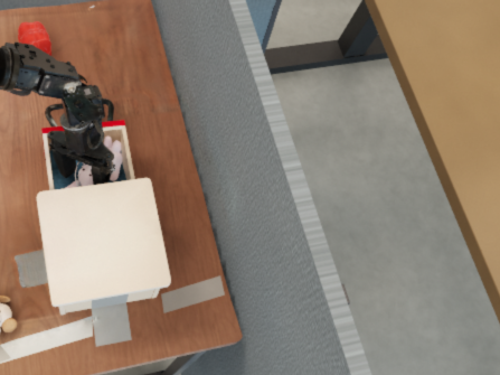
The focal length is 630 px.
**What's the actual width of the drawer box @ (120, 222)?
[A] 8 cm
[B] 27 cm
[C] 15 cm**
[C]

